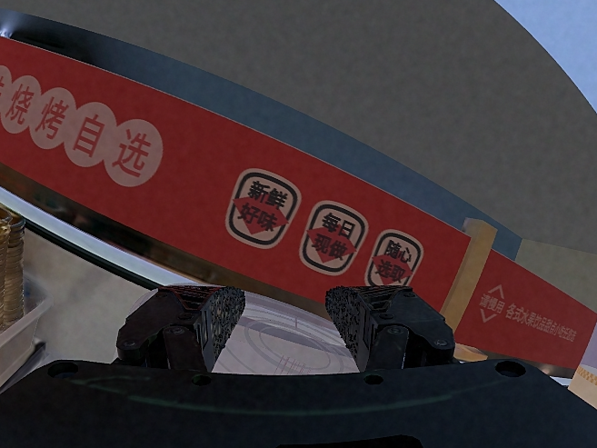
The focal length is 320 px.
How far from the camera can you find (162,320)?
9.2 cm

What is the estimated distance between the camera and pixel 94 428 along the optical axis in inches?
1.04

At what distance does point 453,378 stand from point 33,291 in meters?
0.639

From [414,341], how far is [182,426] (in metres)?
0.073

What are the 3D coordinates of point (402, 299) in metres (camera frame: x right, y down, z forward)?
(0.040, 0.029, 0.116)

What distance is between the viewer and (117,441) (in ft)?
0.083

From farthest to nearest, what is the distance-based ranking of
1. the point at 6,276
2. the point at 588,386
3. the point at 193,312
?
the point at 588,386
the point at 6,276
the point at 193,312

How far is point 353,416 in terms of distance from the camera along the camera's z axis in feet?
0.110

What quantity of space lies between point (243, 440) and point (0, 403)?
3.3 cm

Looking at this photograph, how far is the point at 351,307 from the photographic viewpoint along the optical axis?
12.8cm

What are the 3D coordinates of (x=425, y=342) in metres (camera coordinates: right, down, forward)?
(0.036, 0.033, 0.081)

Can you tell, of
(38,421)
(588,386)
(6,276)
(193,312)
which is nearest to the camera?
(38,421)

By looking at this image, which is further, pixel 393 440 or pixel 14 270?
pixel 14 270

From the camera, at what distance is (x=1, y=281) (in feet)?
0.982

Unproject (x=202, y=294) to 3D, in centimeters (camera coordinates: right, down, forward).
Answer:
(-3.6, 2.7, 11.6)

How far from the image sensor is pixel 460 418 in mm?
31

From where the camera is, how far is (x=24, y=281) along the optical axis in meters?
0.425

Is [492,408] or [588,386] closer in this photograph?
[492,408]

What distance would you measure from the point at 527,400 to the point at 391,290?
9.4 centimetres

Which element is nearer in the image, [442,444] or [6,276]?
[442,444]

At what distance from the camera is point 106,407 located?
0.101 ft

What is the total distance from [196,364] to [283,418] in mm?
42

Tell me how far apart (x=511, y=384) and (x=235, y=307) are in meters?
0.132
